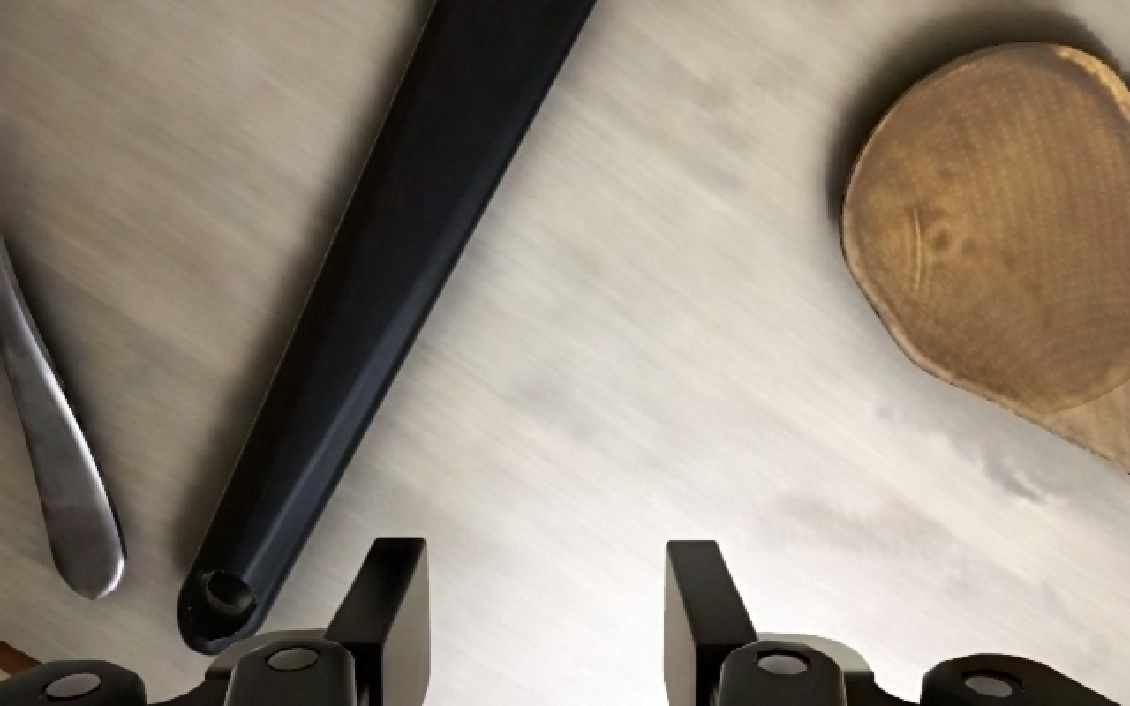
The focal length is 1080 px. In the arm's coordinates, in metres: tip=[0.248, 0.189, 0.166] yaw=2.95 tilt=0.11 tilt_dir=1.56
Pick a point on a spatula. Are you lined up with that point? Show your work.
Spatula: at (442, 180)
Where the gripper would land: (544, 380)
Gap right in the image ~ -0.022 m
Gap up in the image ~ 0.049 m
Image right, in the arm's axes = (cos(yaw), sin(yaw)) = (cos(2.95), sin(2.95)) = (-0.982, 0.190)
Image up, in the arm's axes = (-sin(yaw), cos(yaw)) = (-0.190, -0.982)
Move = gap right * image right + gap up * image up = -0.022 * (-0.982, 0.190) + 0.049 * (-0.190, -0.982) = (0.012, -0.052) m
New position = tip + move = (0.248, 0.189) + (0.012, -0.052) = (0.260, 0.137) m
Length of the move = sqrt(0.012**2 + (-0.052)**2) = 0.053 m
Lined up (within 0.02 m)? 0.053 >= 0.02, so no
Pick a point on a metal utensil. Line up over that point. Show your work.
Metal utensil: at (69, 512)
Where the gripper would land: (544, 380)
Gap right in the image ~ -0.113 m
Gap up in the image ~ -0.031 m
Image right, in the arm's axes = (cos(yaw), sin(yaw)) = (cos(2.95), sin(2.95)) = (-0.982, 0.190)
Image up, in the arm's axes = (-sin(yaw), cos(yaw)) = (-0.190, -0.982)
Move = gap right * image right + gap up * image up = -0.113 * (-0.982, 0.190) + (-0.031) * (-0.190, -0.982) = (0.117, 0.009) m
New position = tip + move = (0.248, 0.189) + (0.117, 0.009) = (0.365, 0.198) m
Length of the move = sqrt(0.117**2 + 0.009**2) = 0.117 m
Already lined up (within 0.02 m)? 0.117 >= 0.02, so no
